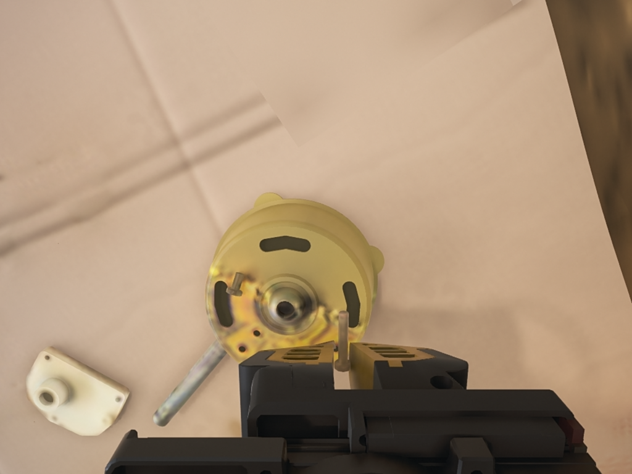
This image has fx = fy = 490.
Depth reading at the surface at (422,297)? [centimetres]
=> 25
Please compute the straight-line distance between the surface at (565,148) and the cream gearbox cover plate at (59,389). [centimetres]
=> 28
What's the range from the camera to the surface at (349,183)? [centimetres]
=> 24
